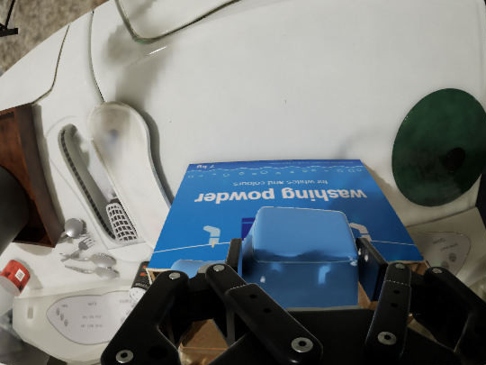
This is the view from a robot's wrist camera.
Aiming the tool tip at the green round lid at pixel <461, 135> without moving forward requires 33.5 cm to the right and 8.3 cm up.
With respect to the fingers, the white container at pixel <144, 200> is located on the left.
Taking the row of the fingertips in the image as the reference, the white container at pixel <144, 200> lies above it.
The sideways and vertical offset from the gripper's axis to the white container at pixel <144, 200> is 23.1 cm to the left and 5.7 cm down.
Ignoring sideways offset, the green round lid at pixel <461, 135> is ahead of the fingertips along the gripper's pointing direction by 26.7 cm.
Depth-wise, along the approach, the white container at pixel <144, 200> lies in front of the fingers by 31.2 cm.
